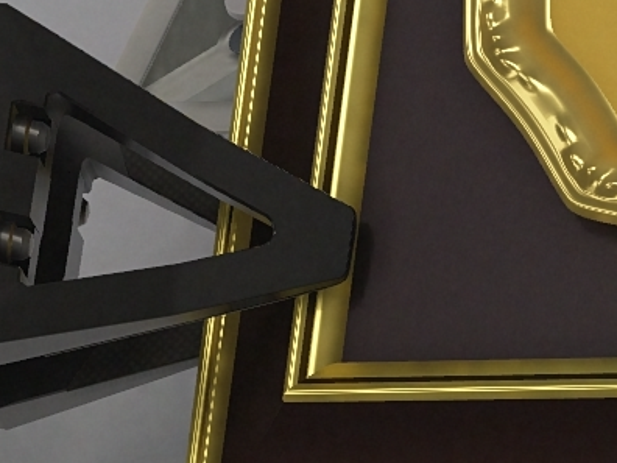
how far away is the spot at pixel 376,388 from the camera in this shot
104.9 cm
How far is the spot at pixel 80,435 to the spot at pixel 393,190?
17.6 cm
quick q: the spot at pixel 337,272 under 200 cm from the cam?
Yes
